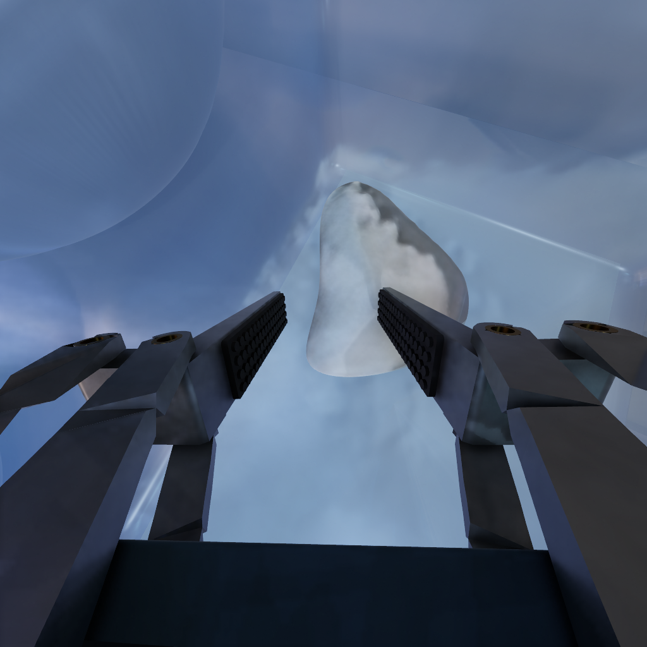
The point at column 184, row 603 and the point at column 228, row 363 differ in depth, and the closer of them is the point at column 184, row 603.
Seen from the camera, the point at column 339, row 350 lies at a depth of 0.141 m.
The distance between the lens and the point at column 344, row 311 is 0.143 m.
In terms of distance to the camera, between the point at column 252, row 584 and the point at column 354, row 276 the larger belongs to the point at column 354, row 276.
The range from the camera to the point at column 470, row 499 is 0.039 m.
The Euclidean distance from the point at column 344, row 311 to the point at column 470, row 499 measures 0.112 m.
